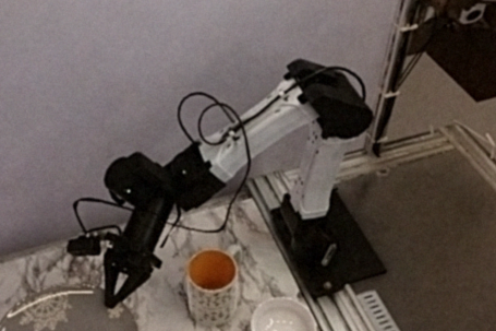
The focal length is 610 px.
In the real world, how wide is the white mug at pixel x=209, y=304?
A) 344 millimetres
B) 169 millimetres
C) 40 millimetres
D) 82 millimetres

D

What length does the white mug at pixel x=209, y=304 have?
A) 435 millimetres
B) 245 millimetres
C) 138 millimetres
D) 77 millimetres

C

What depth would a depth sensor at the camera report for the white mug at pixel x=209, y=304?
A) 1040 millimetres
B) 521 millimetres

A

